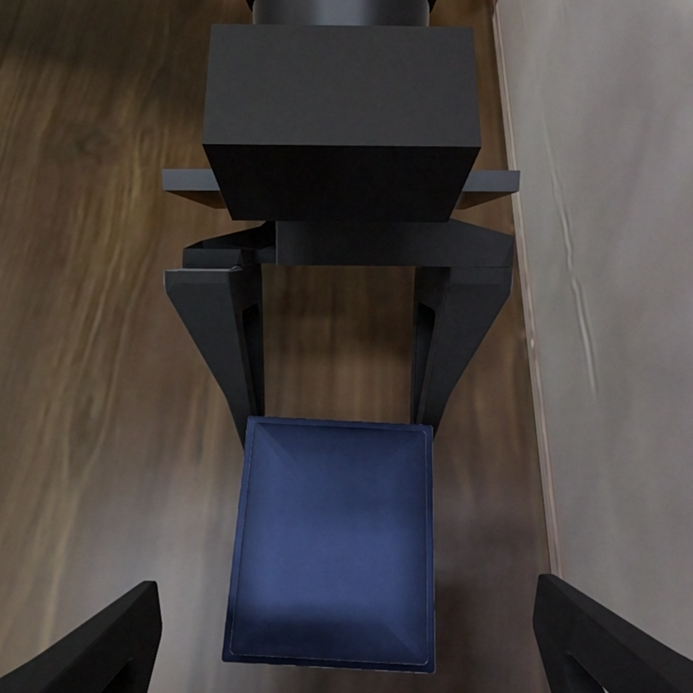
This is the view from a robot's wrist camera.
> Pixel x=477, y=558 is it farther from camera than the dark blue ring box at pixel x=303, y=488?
yes
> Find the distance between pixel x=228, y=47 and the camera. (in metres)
0.081m
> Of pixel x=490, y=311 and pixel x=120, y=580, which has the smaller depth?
pixel x=490, y=311
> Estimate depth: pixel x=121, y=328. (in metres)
0.282m
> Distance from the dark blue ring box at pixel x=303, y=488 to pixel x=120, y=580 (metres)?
0.147m
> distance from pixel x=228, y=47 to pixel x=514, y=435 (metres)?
0.232m
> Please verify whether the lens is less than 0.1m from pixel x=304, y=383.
no
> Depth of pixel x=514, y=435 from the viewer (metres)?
0.266m
